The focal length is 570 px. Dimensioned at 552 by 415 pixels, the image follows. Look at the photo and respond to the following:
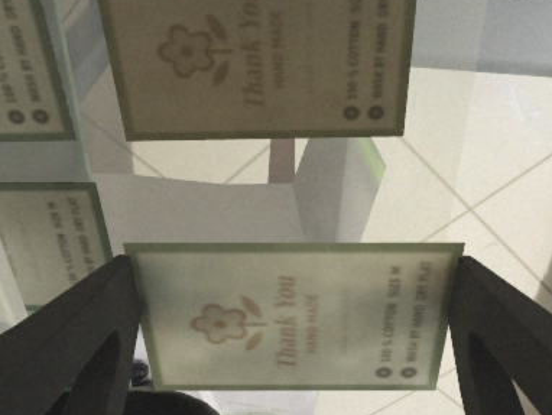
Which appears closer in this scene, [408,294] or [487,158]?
[408,294]

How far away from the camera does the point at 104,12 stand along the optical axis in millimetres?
114

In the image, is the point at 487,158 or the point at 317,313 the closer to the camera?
the point at 317,313

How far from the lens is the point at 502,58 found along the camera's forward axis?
0.895 meters

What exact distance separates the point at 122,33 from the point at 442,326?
0.296 ft

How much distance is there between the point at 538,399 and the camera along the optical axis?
7.7cm

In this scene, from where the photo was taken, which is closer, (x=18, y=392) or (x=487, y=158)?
(x=18, y=392)

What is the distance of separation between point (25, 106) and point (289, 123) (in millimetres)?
60

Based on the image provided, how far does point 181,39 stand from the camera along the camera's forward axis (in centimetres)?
11.7

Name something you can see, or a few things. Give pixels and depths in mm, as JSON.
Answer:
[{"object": "cream card", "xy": [203, 75], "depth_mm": 122}]

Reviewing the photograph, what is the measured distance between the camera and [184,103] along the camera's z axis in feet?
0.412

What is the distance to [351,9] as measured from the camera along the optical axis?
0.368 feet

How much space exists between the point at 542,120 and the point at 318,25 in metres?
1.212

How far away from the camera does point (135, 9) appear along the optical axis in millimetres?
114

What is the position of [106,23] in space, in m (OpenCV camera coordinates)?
(-0.034, -0.037, 0.116)

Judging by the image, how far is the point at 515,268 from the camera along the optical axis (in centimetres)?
142.6

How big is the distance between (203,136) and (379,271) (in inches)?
1.98

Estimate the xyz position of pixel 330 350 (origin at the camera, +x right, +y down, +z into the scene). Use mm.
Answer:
(12, 31, 126)
